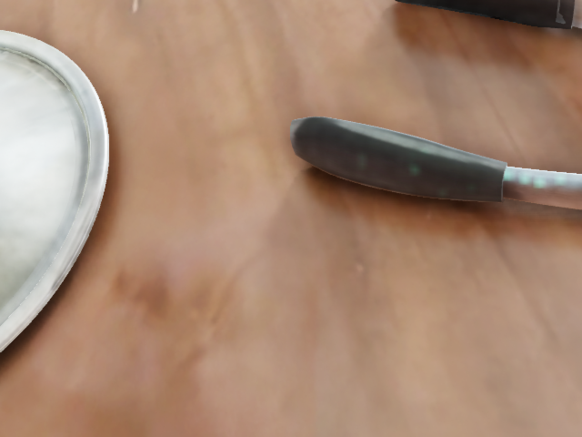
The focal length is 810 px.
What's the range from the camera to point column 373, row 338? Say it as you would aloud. two hundred forty-eight millimetres
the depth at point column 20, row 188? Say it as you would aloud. three hundred two millimetres
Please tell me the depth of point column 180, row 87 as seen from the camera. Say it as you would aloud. three hundred twenty-six millimetres
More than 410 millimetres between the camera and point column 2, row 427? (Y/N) N
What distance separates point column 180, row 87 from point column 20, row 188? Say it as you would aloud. seventy-four millimetres
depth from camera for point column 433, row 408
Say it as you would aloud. two hundred thirty-three millimetres
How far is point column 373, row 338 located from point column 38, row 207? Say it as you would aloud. one hundred thirty-five millimetres
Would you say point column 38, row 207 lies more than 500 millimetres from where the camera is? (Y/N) N
